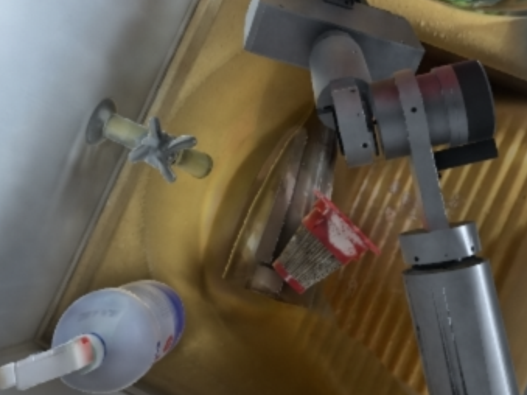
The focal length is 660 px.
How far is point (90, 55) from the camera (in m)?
0.554
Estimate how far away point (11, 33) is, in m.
0.434
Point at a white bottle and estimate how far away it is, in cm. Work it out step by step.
Location: (132, 310)
Edge pixels: (107, 287), (131, 383)
Size in pixels = √((131 − 107)² + (383 − 287)²) = 99 px
Actual size ≈ 8.2 cm
Depth = focal length × actual size ÷ size in pixels = 660 × 8.2 ÷ 99 = 54.7 cm
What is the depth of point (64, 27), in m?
0.494
